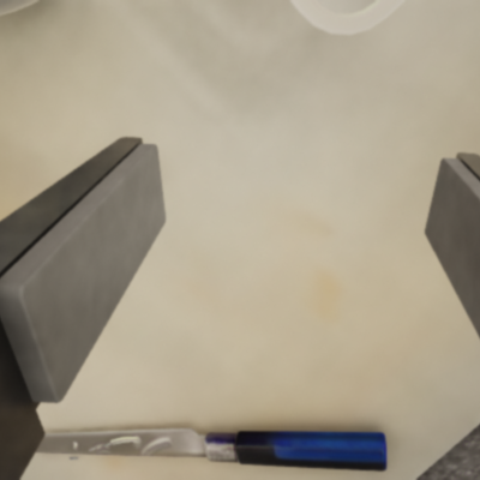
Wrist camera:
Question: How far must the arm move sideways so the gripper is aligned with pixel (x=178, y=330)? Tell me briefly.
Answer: Close to 80 millimetres to the left.

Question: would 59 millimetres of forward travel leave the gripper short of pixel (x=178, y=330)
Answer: Yep

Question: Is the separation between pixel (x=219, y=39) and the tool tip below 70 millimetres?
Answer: Nope

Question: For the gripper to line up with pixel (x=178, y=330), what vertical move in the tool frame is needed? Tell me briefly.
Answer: 162 millimetres down relative to the gripper axis.

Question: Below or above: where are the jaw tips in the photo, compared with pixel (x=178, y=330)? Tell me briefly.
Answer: In the photo, the jaw tips are above pixel (x=178, y=330).

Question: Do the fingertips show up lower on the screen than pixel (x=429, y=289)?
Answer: Nope.

